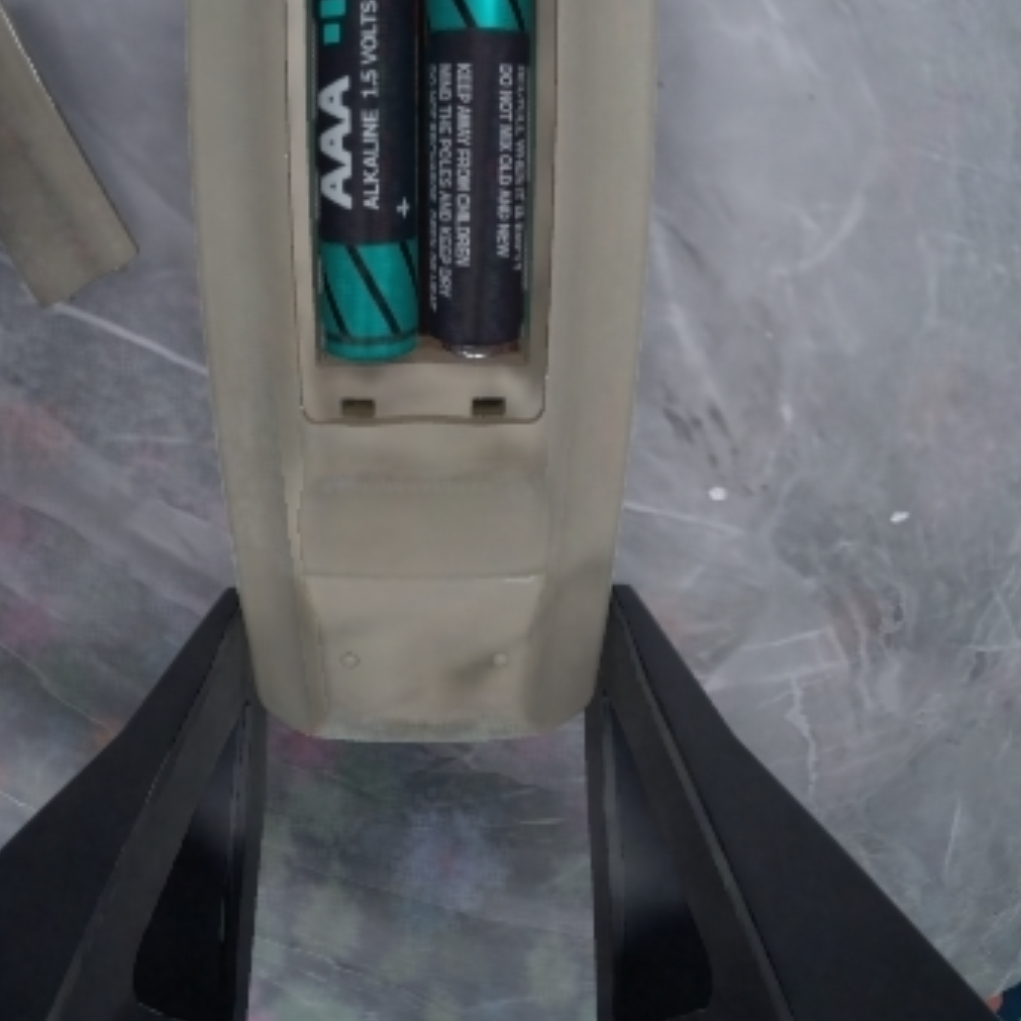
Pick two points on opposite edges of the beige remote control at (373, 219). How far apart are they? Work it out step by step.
True span ≈ 4.8 cm
Edge pixels: (194, 219), (650, 219)
Span in pixels = 650 - 194 = 456 px
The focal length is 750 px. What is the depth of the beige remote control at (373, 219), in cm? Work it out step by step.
Distance from the camera = focal length × true span / span in pixels = 750 × 4.8 / 456 = 7.9 cm
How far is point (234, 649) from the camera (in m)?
0.089
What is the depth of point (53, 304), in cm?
12.1
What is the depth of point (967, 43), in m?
0.087
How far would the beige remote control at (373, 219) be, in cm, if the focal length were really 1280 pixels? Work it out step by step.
Distance from the camera = focal length × true span / span in pixels = 1280 × 4.8 / 456 = 13.5 cm
